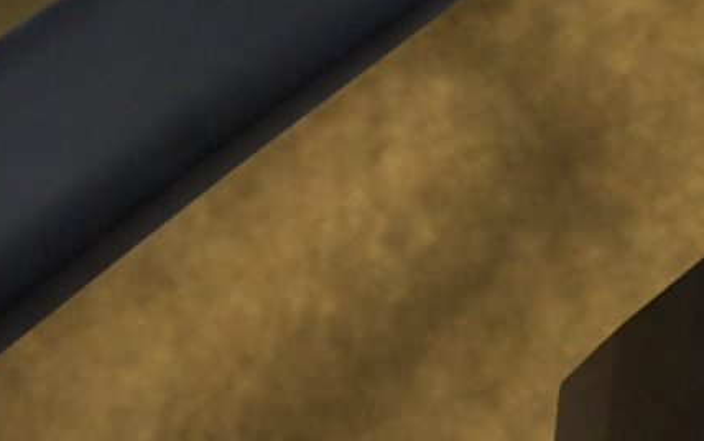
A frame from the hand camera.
pixel (x=380, y=142) depth	30 cm.
pixel (x=499, y=376) z distance from camera	28 cm.
pixel (x=326, y=339) z-depth	29 cm.
